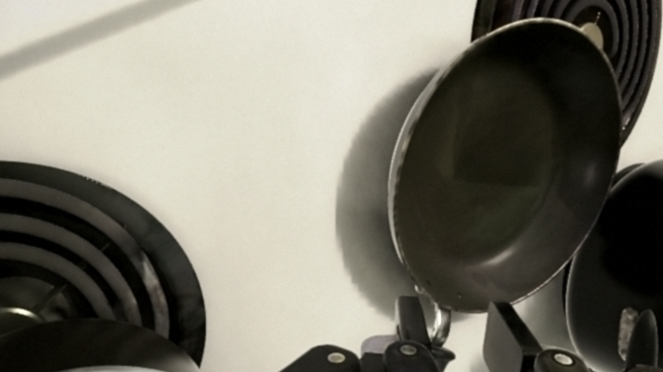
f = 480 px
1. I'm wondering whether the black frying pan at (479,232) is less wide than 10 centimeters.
No.
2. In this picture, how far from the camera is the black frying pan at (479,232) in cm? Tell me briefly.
That's 37.7 centimeters.
